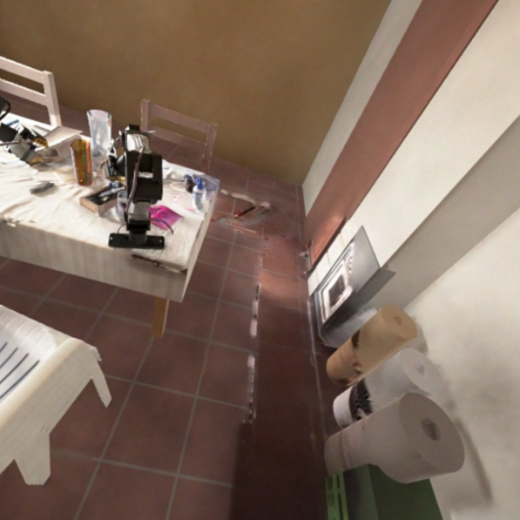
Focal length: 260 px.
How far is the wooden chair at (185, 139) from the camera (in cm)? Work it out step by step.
Physical size ≈ 48.3 cm
Opposite edges: (141, 124), (212, 149)
Apparent size = sqrt((212 - 141)^2 + (149 - 124)^2) = 75 px
Distance = focal length * physical size / apparent size = 260 * 48.3 / 75 = 167.4 cm
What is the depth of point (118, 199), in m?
1.04
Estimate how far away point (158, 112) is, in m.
1.67
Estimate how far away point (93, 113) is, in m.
1.33
